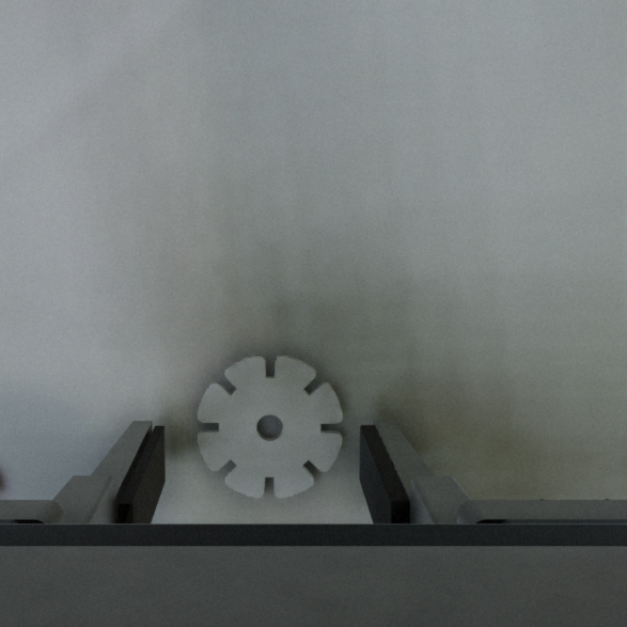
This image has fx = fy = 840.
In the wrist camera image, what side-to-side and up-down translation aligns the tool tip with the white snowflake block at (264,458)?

right by 0 millimeters / down by 4 millimeters

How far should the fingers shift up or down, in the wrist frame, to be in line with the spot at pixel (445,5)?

up by 95 millimeters

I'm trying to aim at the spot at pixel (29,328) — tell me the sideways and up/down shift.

left by 52 millimeters / up by 25 millimeters

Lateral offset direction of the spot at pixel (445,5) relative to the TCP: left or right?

right

